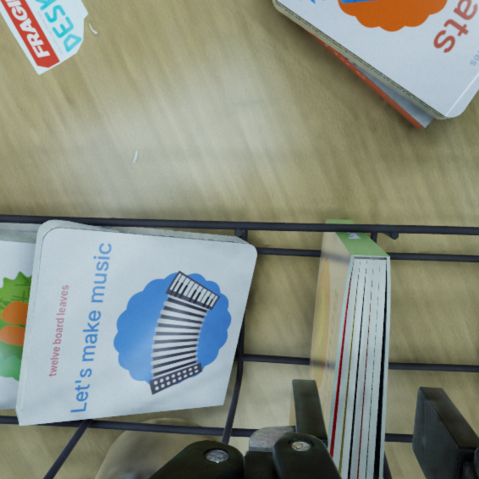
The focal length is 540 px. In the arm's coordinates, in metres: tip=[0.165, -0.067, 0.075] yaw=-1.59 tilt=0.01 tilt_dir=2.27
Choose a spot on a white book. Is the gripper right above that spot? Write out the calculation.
White book: at (141, 333)
Going straight down, the gripper lands at: (329, 303)
Error right in the image ≈ -0.090 m
Error up in the image ≈ -0.007 m
Image right, in the arm's axes = (cos(yaw), sin(yaw)) = (cos(-1.59), sin(-1.59)) = (-0.019, -1.000)
Image up, in the arm's axes = (-sin(yaw), cos(yaw)) = (1.000, -0.019)
Move = error right * image right + error up * image up = -0.090 * (-0.019, -1.000) + (-0.007) * (1.000, -0.019) = (-0.005, 0.090) m
New position = tip + move = (0.165, -0.067) + (-0.005, 0.090) = (0.160, 0.023) m
Length of the move = sqrt((-0.005)^2 + 0.090^2) = 0.090 m
Lined up (within 0.02 m)? 0.090 >= 0.02, so no
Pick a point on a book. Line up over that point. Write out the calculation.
Book: at (421, 121)
Going straight down, the gripper lands at: (329, 303)
Error right in the image ≈ 0.034 m
Error up in the image ≈ 0.095 m
Image right, in the arm's axes = (cos(yaw), sin(yaw)) = (cos(-1.59), sin(-1.59)) = (-0.019, -1.000)
Image up, in the arm's axes = (-sin(yaw), cos(yaw)) = (1.000, -0.019)
Move = error right * image right + error up * image up = 0.034 * (-0.019, -1.000) + 0.095 * (1.000, -0.019) = (0.094, -0.036) m
New position = tip + move = (0.165, -0.067) + (0.094, -0.036) = (0.259, -0.103) m
Length of the move = sqrt(0.094^2 + (-0.036)^2) = 0.101 m
Lined up before moving (within 0.02 m)? 0.101 >= 0.02, so no
